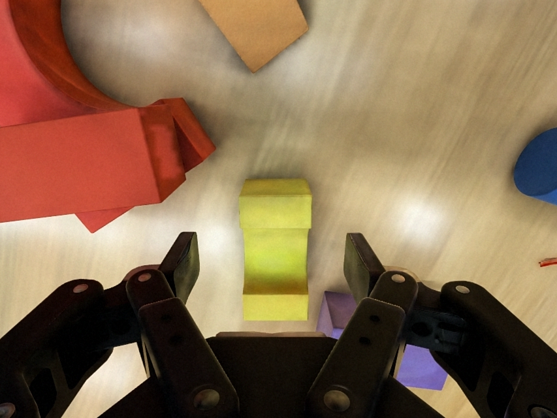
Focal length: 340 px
Seen from the camera, of the small red block near (29, 179) and the yellow block near (274, 219) the further one is the yellow block.
Between the small red block near (29, 179) and the yellow block near (274, 219), the distance is 10.6cm.
Between the spot at pixel (287, 229) and the spot at pixel (217, 275), the object deeper in the scene is the spot at pixel (217, 275).
From the camera, the spot at pixel (226, 307) is more distant than the spot at pixel (138, 172) by 10.9cm.
The spot at pixel (287, 229) and the spot at pixel (108, 0) are 15.3cm apart.
A string stretched from the spot at pixel (138, 172) to the spot at pixel (226, 307) would measure 13.7cm.
The distance between the lens and the spot at pixel (14, 138) is 12.2cm.
The estimated depth of the spot at pixel (221, 232) from the camera is 21.6cm.
